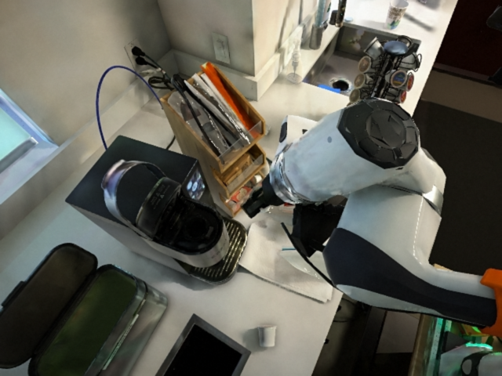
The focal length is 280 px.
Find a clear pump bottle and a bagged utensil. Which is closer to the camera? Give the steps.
Clear pump bottle: at (296, 70), depth ≈ 118.2 cm
Bagged utensil: at (216, 109), depth ≈ 68.2 cm
Comparison: 68.2 < 118.2
Closer to the camera: bagged utensil
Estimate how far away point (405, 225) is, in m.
0.27
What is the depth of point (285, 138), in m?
0.38
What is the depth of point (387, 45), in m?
0.80
